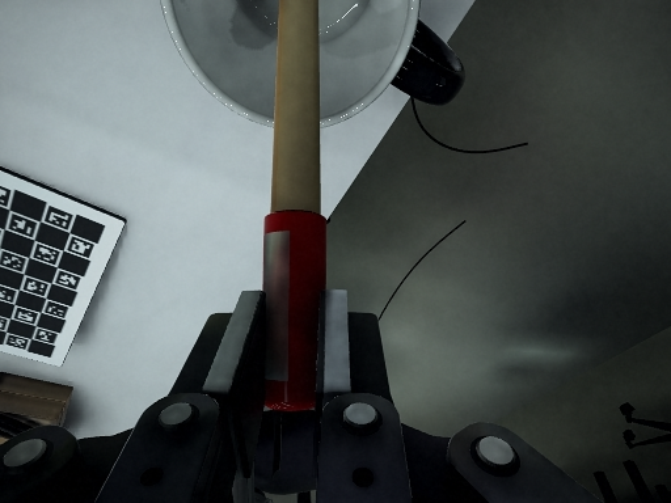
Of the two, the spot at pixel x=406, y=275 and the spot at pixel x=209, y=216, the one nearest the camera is the spot at pixel x=209, y=216.
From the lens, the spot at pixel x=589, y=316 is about 1651 mm away.
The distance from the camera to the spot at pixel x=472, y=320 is 1651 mm.
